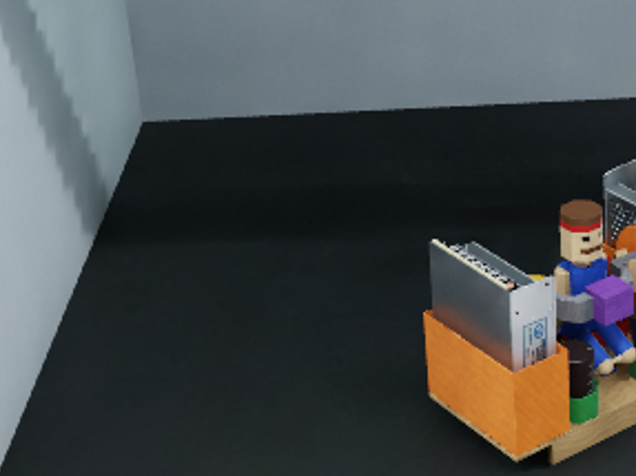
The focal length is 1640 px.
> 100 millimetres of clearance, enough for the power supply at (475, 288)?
yes
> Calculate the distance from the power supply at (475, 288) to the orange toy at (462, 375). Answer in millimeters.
Looks like 79 millimetres.
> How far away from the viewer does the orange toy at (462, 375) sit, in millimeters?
The orange toy at (462, 375) sits about 1192 millimetres away.
